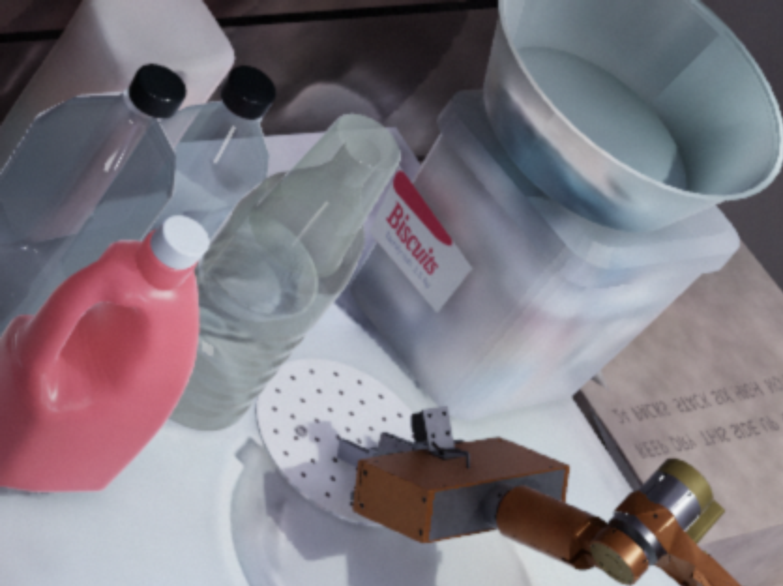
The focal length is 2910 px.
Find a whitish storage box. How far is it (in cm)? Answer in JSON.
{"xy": [439, 246], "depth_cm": 241.1}
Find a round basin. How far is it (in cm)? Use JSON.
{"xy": [635, 77], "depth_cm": 249.7}
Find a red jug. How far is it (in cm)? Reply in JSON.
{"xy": [135, 345], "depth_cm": 208.2}
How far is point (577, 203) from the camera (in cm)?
233.9
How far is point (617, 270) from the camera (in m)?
2.360
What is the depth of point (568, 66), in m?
2.468
